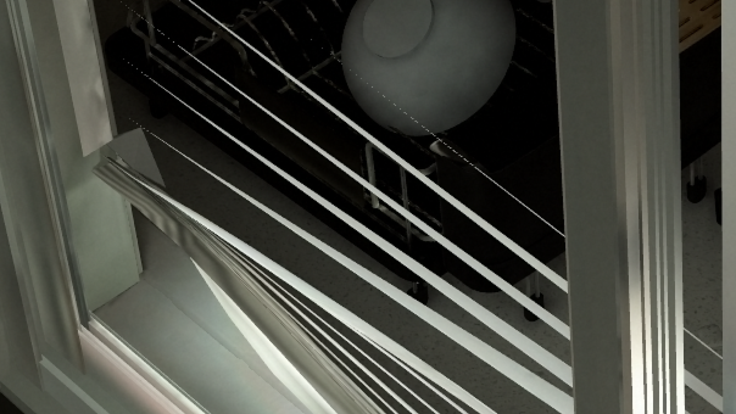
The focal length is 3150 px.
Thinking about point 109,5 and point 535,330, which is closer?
point 535,330

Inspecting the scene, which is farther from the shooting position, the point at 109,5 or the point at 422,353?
the point at 109,5

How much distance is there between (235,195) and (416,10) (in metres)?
0.25

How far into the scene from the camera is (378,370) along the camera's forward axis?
2545 millimetres

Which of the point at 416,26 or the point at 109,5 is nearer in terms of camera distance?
the point at 416,26

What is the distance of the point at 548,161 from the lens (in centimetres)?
245.8

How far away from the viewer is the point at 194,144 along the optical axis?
2758mm

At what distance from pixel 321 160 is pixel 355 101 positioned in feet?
0.31

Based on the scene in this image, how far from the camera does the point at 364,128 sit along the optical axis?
268.0 cm

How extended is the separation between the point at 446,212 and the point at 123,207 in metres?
0.28

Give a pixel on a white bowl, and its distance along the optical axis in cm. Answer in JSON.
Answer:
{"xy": [450, 72], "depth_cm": 256.3}

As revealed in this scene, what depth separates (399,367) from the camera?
2.55m

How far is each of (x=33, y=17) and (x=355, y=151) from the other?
41.0 cm

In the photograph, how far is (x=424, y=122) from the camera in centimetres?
258.8

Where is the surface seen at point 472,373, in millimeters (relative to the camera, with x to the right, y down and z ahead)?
(84, 134, 2535)

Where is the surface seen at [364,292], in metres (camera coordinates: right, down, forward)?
(-0.003, 0.071, 2.610)

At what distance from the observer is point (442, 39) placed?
2564 mm

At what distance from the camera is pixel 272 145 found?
263.7 cm
